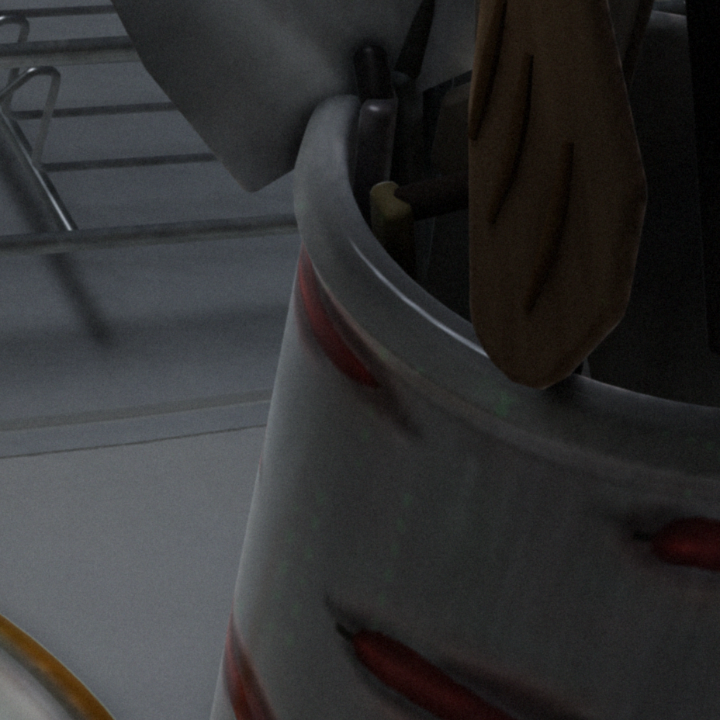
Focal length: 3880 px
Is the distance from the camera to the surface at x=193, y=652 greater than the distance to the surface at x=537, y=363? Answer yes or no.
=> yes
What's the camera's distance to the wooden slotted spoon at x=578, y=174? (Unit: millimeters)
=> 621 millimeters
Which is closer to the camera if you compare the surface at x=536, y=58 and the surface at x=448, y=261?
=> the surface at x=536, y=58
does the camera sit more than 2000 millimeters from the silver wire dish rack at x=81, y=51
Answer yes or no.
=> no
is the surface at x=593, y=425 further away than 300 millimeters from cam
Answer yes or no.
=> yes
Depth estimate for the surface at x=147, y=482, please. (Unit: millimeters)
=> 918 millimeters
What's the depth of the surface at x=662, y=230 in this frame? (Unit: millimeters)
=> 807 millimeters
